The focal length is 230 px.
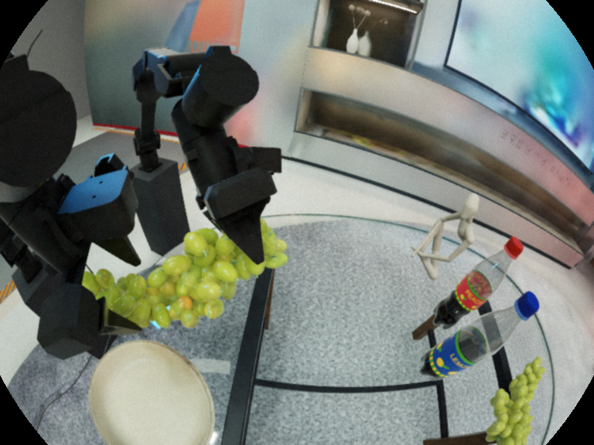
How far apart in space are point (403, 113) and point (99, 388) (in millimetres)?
1654

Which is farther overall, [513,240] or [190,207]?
[190,207]

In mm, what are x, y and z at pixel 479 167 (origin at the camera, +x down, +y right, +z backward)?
(-451, 1484, -1428)

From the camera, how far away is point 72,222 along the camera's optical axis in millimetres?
104

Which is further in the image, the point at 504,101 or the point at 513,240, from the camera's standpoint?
the point at 504,101

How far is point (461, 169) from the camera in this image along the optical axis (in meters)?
1.50

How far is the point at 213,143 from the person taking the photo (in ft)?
0.75

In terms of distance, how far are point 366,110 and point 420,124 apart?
0.42 m

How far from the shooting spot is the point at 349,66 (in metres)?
1.12

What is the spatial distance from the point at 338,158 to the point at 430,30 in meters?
1.07

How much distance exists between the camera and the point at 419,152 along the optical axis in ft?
5.12

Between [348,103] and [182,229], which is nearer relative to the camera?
[182,229]

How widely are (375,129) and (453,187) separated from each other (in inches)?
28.25

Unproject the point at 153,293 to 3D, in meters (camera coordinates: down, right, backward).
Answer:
(0.081, -0.161, -0.216)

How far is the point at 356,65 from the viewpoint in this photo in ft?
3.63

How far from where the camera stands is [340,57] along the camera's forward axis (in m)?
1.10

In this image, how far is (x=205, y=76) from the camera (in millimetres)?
148
